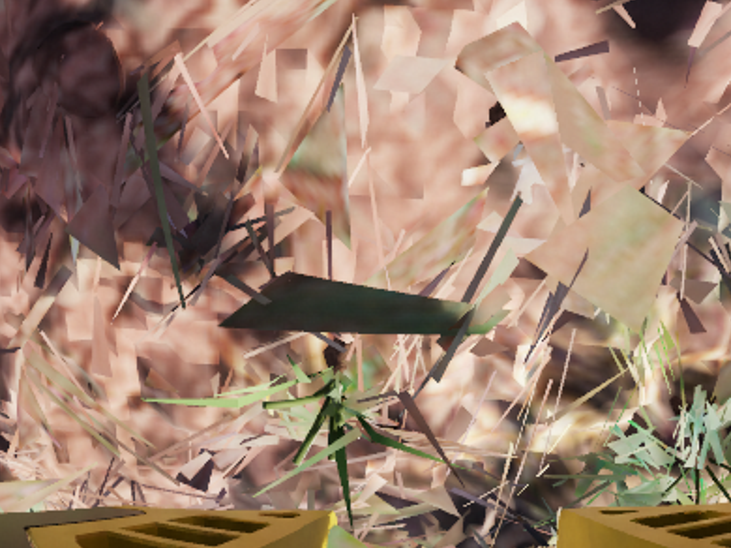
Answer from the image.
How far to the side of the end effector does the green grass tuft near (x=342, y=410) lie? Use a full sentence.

Measured left/right from the fingertips, the green grass tuft near (x=342, y=410) sits 2.0 cm left.

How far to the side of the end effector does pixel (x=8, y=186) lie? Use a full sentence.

Measured left/right from the fingertips, pixel (x=8, y=186) sits 11.6 cm left.

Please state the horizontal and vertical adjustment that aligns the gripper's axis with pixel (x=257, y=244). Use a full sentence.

The in-plane displacement from the gripper axis to pixel (x=257, y=244) amounts to 3.3 cm left and 5.2 cm up.

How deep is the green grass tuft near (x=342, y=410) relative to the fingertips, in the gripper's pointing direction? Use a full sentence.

The approach depth from the fingertips to the green grass tuft near (x=342, y=410) is about 2.0 cm.

